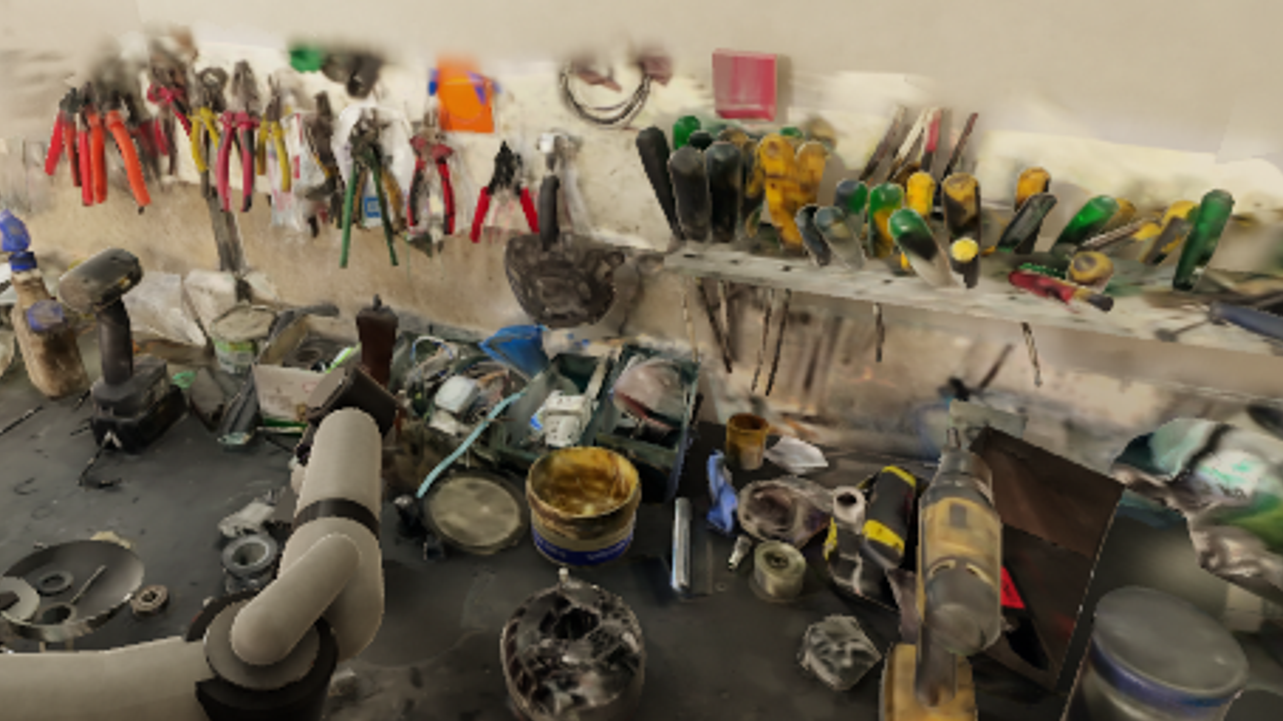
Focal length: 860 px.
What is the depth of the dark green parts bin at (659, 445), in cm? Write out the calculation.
Real size ~ 11.7 cm
Edge pixels: (599, 414), (693, 438)
Size in the image = sqrt((693 - 599)**2 + (438 - 414)**2) = 97 px
Depth = focal length * real size / size in the image = 860 * 11.7 / 97 = 103.7 cm
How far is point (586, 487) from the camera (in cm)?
99.0
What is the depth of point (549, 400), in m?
1.087
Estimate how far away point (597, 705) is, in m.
0.690
